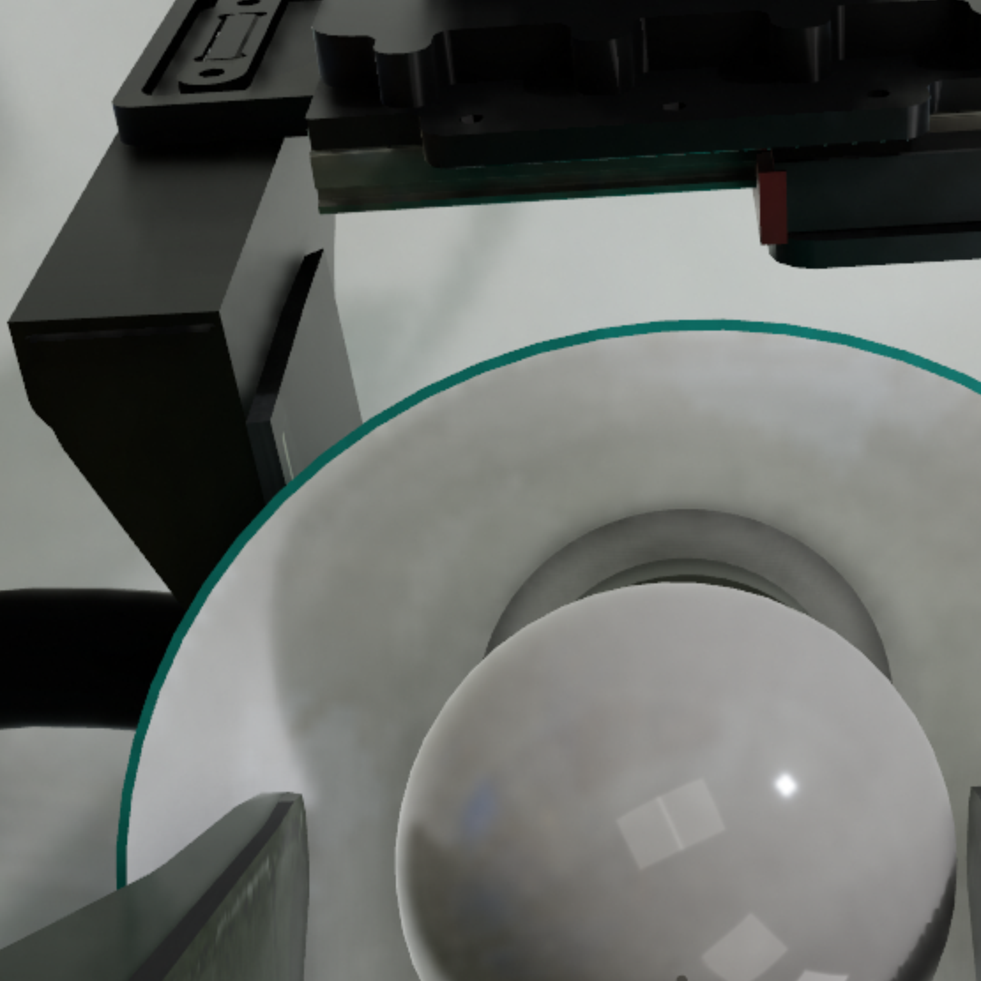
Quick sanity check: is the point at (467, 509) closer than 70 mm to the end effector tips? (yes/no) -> yes
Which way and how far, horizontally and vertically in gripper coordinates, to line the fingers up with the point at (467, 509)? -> The sideways and vertical offset from the gripper's axis to the point at (467, 509) is 20 mm to the left and 39 mm up.
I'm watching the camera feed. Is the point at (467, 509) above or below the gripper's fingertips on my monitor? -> The point at (467, 509) appears above the gripper's fingertips in the image.
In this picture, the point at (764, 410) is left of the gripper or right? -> Right, no doubt.
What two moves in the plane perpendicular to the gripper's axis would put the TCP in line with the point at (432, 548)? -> It needs 25 mm to the left and 34 mm up.
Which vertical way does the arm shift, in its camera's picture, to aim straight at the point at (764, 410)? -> Looks like up.
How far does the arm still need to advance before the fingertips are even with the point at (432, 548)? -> The point at (432, 548) is 25 mm ahead.
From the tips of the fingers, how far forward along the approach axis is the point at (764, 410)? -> 16 mm more.
